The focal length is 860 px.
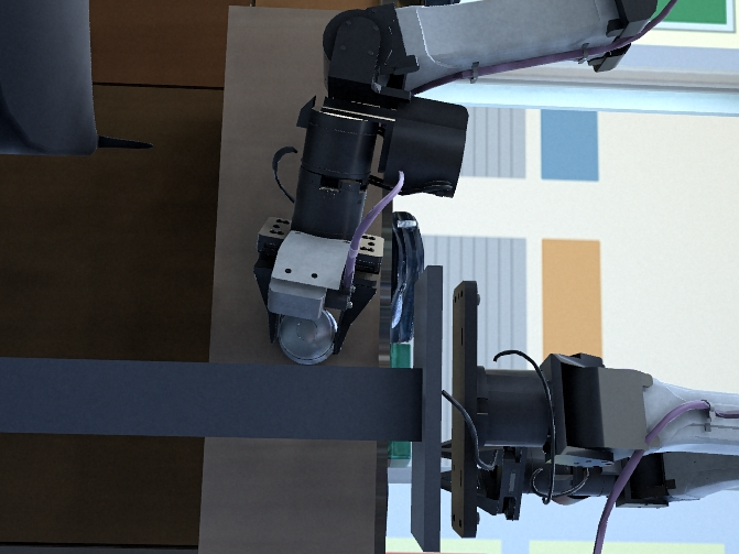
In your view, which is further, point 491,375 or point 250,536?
point 250,536

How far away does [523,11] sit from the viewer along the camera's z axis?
2.300 ft

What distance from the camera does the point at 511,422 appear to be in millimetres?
673

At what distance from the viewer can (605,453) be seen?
2.288ft

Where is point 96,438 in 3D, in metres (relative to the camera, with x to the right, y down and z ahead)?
(-0.310, 0.184, 0.978)

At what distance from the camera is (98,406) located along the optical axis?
65.1cm

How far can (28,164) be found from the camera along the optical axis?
102.2 centimetres

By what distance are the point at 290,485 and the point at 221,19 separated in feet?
1.957

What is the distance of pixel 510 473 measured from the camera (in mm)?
955

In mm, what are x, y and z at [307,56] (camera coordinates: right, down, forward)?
(-59, -211, 818)

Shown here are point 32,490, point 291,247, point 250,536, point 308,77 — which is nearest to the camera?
point 291,247

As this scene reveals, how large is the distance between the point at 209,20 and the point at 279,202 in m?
0.379

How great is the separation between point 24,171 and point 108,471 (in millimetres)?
367

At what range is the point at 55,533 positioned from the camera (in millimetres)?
961

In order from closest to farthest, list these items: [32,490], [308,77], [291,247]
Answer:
[291,247] → [308,77] → [32,490]

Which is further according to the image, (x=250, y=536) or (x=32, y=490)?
(x=32, y=490)

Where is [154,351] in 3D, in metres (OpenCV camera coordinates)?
(-0.248, 0.087, 0.996)

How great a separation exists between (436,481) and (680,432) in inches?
8.89

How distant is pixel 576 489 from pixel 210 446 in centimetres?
41.2

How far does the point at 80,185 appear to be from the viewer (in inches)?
40.20

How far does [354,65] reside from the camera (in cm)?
66.9

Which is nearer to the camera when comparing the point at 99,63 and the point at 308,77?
the point at 308,77

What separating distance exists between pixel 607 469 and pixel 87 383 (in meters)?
0.585
